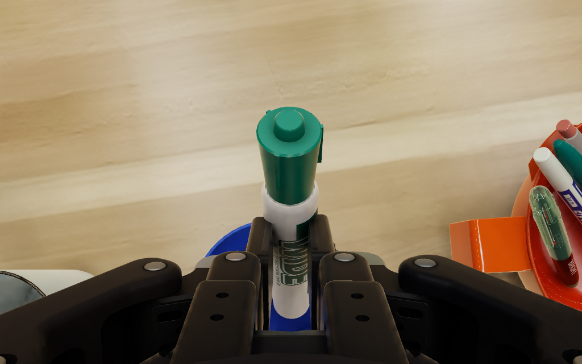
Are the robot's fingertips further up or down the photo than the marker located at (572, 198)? The robot's fingertips are further down in the photo.
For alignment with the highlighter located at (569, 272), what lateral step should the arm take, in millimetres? I'd say 161mm right.
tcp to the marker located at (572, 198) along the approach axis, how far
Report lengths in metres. I'd say 0.112m.
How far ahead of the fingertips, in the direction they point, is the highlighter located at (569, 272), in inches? The highlighter located at (569, 272): 5.4in.
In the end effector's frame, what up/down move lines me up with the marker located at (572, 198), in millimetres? Move the gripper 14mm down.
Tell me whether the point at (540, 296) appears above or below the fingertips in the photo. The point at (540, 296) appears below the fingertips in the photo.
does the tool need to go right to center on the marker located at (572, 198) yes
